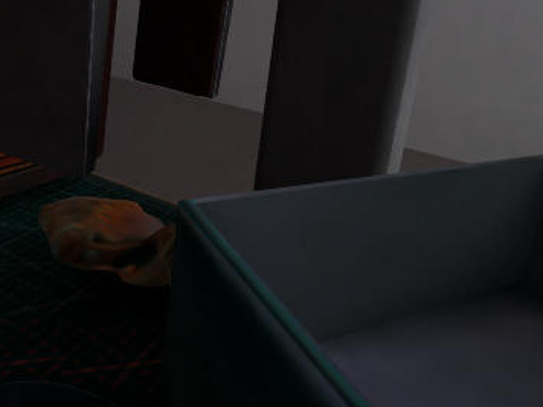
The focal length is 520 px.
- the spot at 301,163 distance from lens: 0.590 metres
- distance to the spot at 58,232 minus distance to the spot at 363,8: -0.309 metres
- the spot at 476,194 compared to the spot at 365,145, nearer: the spot at 476,194
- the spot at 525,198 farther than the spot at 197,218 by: 0.108 metres
